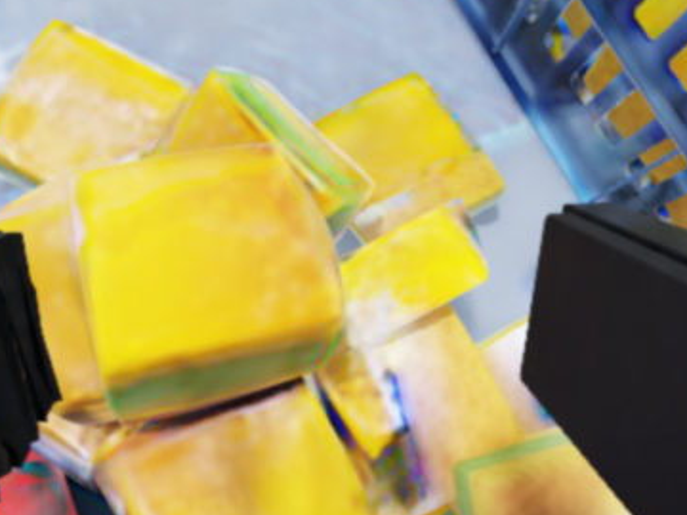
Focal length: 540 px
Query: Does pixel column 237, row 237 appear deeper in the image than pixel column 65, row 493?
Result: No.
Query: Does the wrapped cake block at column 208, row 243 appear deeper in the image than pixel column 546, row 311?
Result: Yes.
Query: Does pixel column 126, row 489 appear deeper in the image than pixel column 416, row 239?
Result: No.
